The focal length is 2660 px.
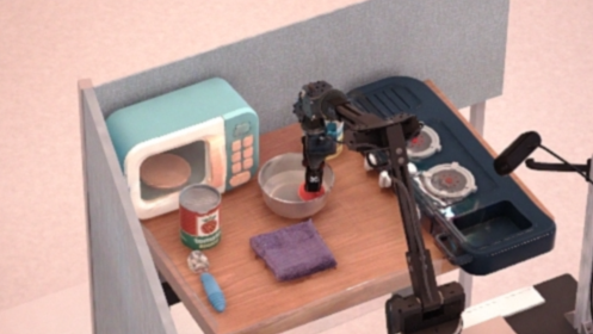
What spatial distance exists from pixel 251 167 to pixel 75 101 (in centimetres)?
136.8

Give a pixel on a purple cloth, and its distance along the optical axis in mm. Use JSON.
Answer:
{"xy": [297, 241], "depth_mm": 4123}

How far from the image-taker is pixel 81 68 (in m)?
5.621

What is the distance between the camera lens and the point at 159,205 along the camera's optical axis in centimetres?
417.6

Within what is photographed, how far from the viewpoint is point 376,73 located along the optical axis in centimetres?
440.4

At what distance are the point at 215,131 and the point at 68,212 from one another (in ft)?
3.895

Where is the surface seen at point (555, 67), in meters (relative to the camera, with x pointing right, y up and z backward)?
(0.549, 0.211, -5.639)

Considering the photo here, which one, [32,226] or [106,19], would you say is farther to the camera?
[106,19]

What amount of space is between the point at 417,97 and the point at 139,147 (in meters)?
0.520

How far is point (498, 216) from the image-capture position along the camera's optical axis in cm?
417.4

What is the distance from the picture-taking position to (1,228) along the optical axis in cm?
523.6

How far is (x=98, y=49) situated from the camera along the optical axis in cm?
567.1

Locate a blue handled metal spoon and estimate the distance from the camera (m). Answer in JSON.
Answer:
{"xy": [195, 260], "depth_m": 4.109}

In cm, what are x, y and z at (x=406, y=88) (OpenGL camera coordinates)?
(18.0, 12.8, -437.2)

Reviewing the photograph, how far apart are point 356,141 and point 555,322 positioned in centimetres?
46.5

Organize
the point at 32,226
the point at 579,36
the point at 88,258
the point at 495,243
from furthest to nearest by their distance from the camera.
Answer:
the point at 579,36 → the point at 32,226 → the point at 88,258 → the point at 495,243

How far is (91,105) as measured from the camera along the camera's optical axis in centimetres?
409.2

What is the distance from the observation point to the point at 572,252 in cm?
520.0

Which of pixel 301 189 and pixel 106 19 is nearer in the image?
pixel 301 189

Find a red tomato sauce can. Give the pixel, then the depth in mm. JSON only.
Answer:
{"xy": [207, 226], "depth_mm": 4101}
